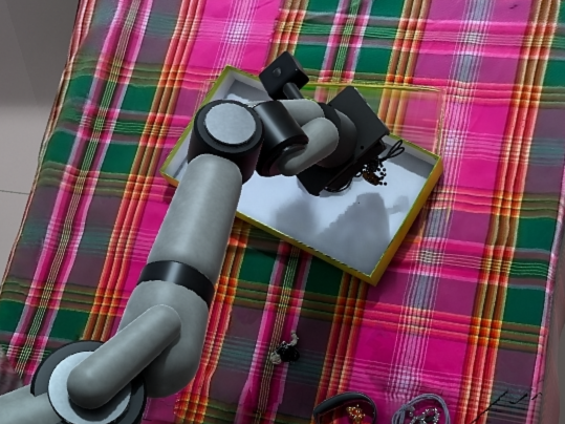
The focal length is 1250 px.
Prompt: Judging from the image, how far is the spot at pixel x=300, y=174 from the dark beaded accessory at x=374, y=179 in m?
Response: My estimate is 0.10 m.

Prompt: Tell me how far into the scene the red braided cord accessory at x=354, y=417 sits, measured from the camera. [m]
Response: It's 1.27 m away.

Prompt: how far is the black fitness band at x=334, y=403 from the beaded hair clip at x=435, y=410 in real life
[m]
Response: My estimate is 0.10 m.

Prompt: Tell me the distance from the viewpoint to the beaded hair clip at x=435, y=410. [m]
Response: Approximately 1.26 m.

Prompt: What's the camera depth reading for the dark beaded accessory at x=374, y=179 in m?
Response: Looks like 1.33 m.

